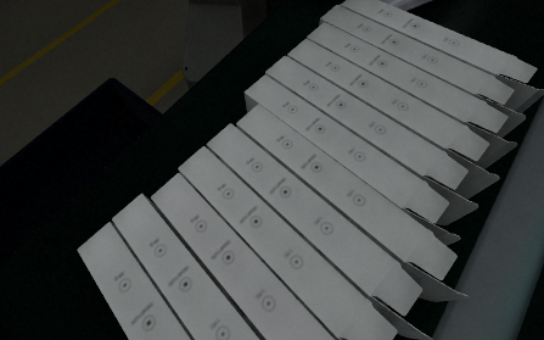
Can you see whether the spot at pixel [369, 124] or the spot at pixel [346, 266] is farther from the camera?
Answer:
The spot at pixel [369, 124]
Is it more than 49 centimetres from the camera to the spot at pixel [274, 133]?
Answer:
No
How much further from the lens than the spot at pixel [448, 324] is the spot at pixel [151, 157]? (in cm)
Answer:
Roughly 5.6 centimetres
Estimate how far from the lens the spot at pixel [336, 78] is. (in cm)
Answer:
Roughly 28.2 centimetres
